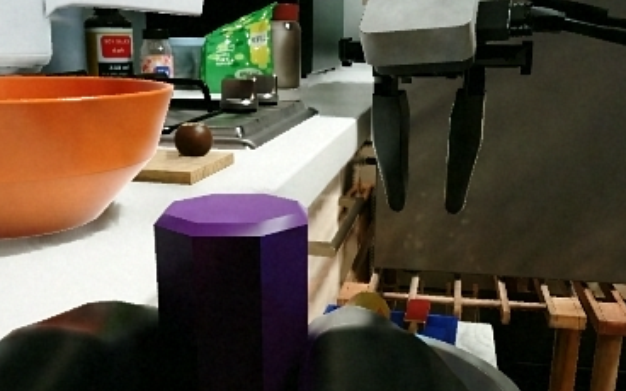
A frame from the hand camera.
Would the orange bowl at <99, 126> be farther from the viewpoint than the brown ball at <191, 145>? -> No.
Which is at a greater distance from the camera, point <569, 68> or point <409, 56>? -> Between point <569, 68> and point <409, 56>, the greater distance from the camera belongs to point <569, 68>.
How far off is point <211, 294> from whoever took this picture? -> The distance from the camera to point <211, 294> is 66 millimetres.
State how much farther from the camera point <55, 53> is than point <68, 160>. -> Point <55, 53> is farther from the camera than point <68, 160> by 614 millimetres.
Report the depth value at point <449, 340>. -> Measured from the camera, point <449, 340> is 389 millimetres away.
Does the gap between the lens and point <111, 118> exceed 100 millimetres? -> Yes.
